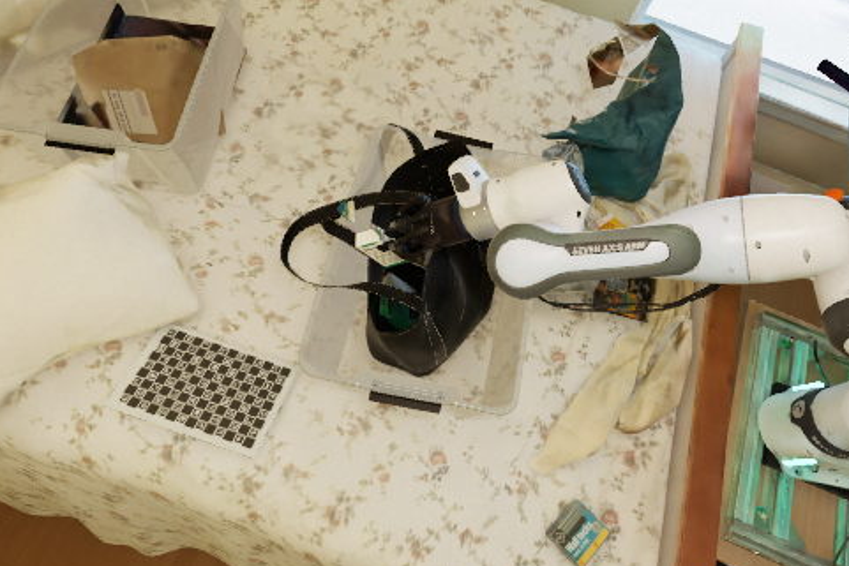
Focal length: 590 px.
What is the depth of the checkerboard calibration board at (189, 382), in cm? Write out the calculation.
True size ≈ 30.6 cm
Endpoints: (134, 363), (276, 413)
Apparent size = √((276 - 134)² + (413 - 363)²) = 151 px
Distance = focal length · true size / apparent size = 590 · 30.6 / 151 = 119.6 cm
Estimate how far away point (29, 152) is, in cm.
143.1
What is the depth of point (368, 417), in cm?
120.6
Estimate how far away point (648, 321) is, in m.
1.34
